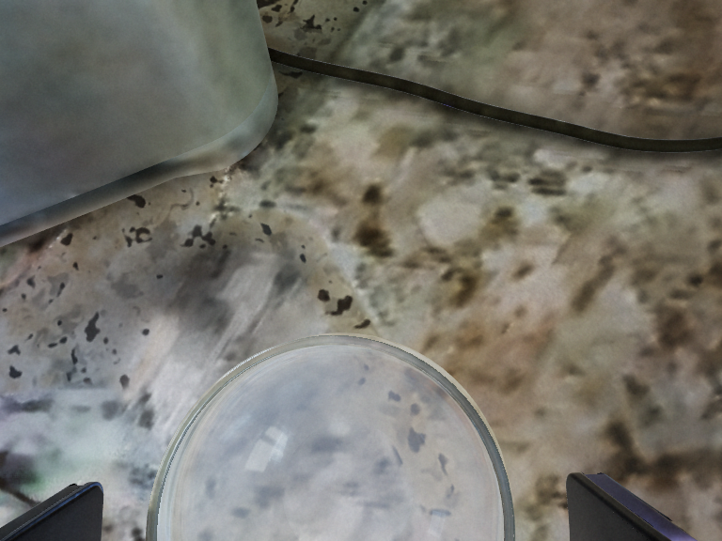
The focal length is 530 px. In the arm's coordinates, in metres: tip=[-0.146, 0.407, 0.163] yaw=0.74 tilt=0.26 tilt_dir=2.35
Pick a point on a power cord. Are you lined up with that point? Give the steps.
Power cord: at (353, 75)
Going straight down, the gripper lands at: (348, 494)
Error right in the image: about 0.002 m
Error up in the image: about 0.169 m
Image right, in the arm's axes = (cos(yaw), sin(yaw)) = (cos(0.74), sin(0.74)) = (0.738, 0.674)
Image up, in the arm's axes = (-sin(yaw), cos(yaw)) = (-0.674, 0.738)
Move = error right * image right + error up * image up = 0.002 * (0.738, 0.674) + 0.169 * (-0.674, 0.738) = (-0.112, 0.126) m
Goal = tip + move = (-0.146, 0.407) + (-0.112, 0.126) = (-0.258, 0.533) m
Length of the move = sqrt((-0.112)^2 + 0.126^2) = 0.169 m
Lined up (within 0.02 m)? 0.169 >= 0.02, so no
